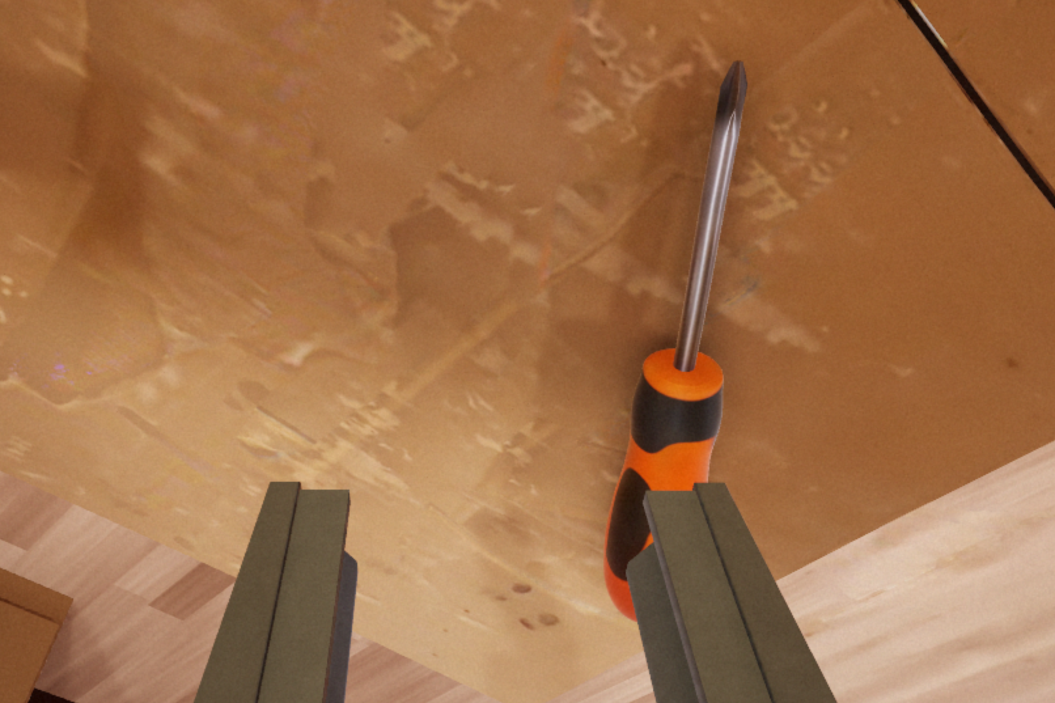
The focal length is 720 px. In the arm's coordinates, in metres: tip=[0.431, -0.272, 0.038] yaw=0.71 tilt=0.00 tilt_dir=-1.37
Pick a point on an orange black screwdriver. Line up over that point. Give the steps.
Orange black screwdriver: at (686, 428)
Spot straight below the gripper: (476, 267)
Offset right in the image: about 0.053 m
Offset up in the image: about -0.034 m
Image right, in the arm's axes = (cos(yaw), sin(yaw)) = (cos(0.71), sin(0.71)) = (0.758, 0.652)
Image up, in the arm's axes = (-sin(yaw), cos(yaw)) = (-0.652, 0.758)
Move = offset right * image right + offset up * image up = 0.053 * (0.758, 0.652) + (-0.034) * (-0.652, 0.758) = (0.062, 0.009) m
Target = tip + move = (0.431, -0.272) + (0.062, 0.009) = (0.493, -0.263) m
Distance to move = sqrt(0.062^2 + 0.009^2) = 0.063 m
Lined up before moving (within 0.02 m)? 0.063 >= 0.02, so no
